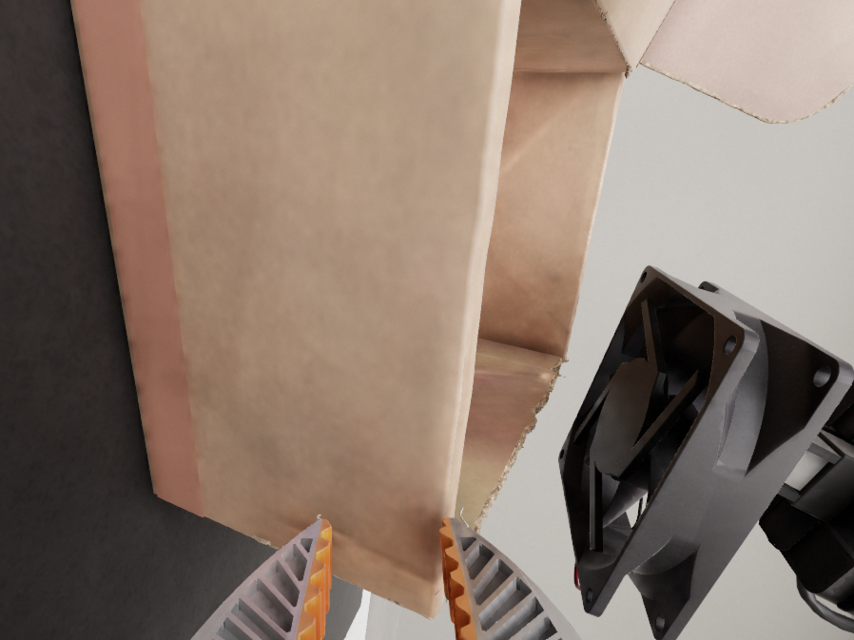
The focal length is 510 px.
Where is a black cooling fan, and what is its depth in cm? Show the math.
Pixel: (656, 411)
Edges: (583, 603), (758, 309)
Size in the image = √((758 − 583)² + (603 − 309)²) = 342 px
True size ≈ 9.8 cm
Depth = focal length × true size / size in the image = 510 × 9.8 / 342 = 14.6 cm
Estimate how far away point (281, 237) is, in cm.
9.0
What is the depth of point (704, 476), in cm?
12.6
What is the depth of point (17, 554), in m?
0.10
